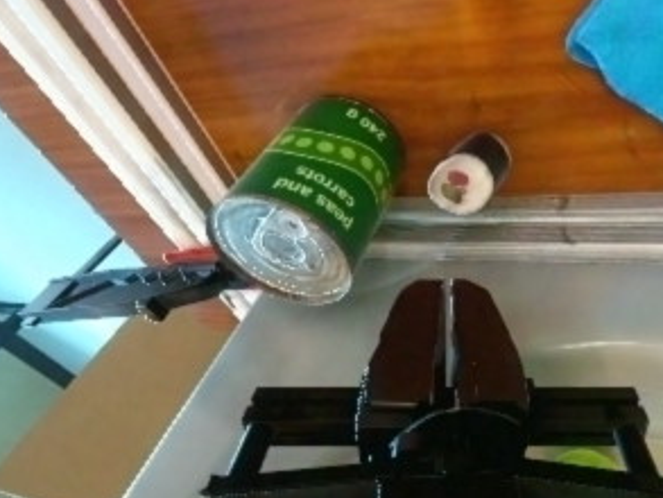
Operator: Depth to pixel [250, 379], please. Give it in m.
Robot: 0.224 m
Operator: Pixel [250, 173]: more than 0.13 m from the lens or not?
Robot: yes
Operator: For this image, determine the depth of pixel [114, 481]. Give it in m.
Robot: 0.473 m
Operator: Depth estimate for pixel [218, 327], please. Give it in m.
Robot: 0.495 m
Operator: Guess how far pixel [612, 299] is from the lens. Give it in m.
Robot: 0.169 m
Operator: Pixel [315, 478] nearer to the lens than pixel [193, 435]?
Robot: yes
Operator: What's the straight distance from pixel [315, 478] over to pixel [250, 173]? Give it in m.
Robot: 0.131 m
